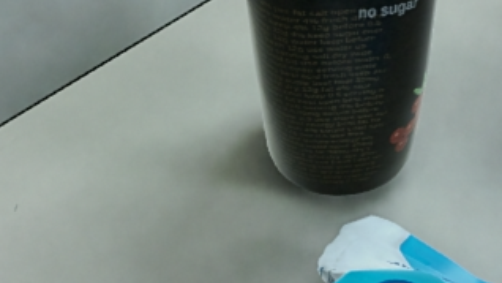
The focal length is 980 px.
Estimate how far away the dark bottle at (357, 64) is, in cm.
34.7
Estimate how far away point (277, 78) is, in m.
0.340
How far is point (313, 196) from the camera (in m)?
0.397
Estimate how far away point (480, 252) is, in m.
0.381
